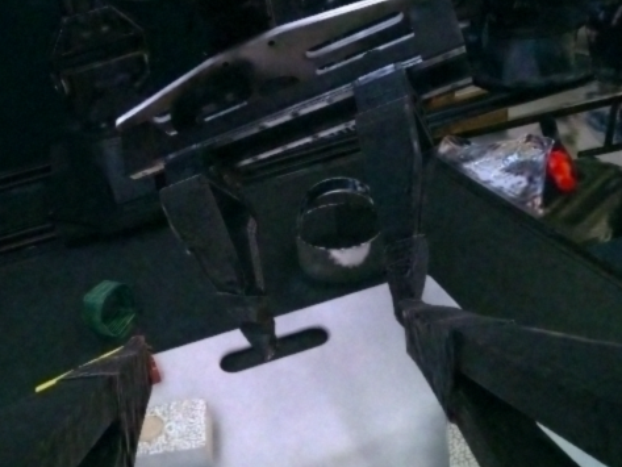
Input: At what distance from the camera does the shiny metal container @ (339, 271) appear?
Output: It's roughly 47.0 cm from the lens.
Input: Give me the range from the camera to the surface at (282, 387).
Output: 38.0 cm from the camera.
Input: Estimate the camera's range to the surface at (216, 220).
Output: The surface at (216, 220) sits about 22.8 cm away.
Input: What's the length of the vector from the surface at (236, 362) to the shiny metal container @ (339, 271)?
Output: Roughly 11.5 cm in a straight line.
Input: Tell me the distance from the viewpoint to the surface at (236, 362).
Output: The depth is 41.2 cm.
